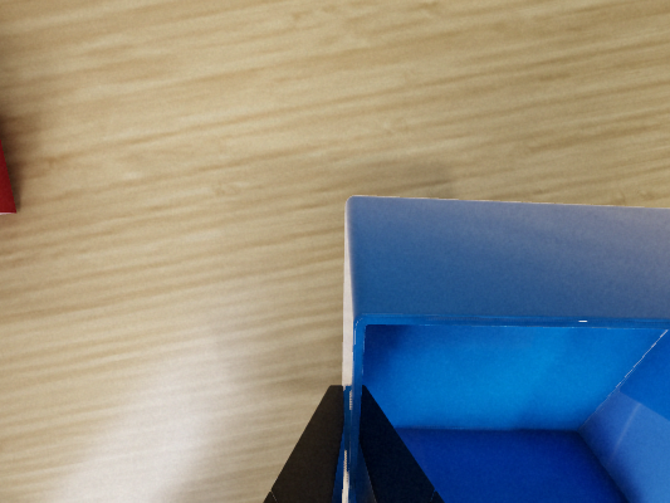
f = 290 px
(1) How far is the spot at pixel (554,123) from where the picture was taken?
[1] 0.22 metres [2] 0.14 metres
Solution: 2
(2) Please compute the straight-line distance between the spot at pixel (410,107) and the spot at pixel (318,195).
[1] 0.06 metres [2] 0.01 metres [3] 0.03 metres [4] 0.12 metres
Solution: 1
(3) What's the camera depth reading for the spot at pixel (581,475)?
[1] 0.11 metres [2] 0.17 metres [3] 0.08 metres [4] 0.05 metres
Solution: 1
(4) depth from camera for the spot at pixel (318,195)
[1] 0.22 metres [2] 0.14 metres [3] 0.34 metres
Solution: 2
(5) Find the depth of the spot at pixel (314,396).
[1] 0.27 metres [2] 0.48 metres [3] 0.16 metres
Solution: 3
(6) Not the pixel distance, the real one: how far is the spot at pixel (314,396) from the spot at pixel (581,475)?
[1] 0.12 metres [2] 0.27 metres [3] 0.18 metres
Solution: 1
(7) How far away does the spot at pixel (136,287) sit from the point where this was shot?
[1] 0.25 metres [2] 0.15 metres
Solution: 2
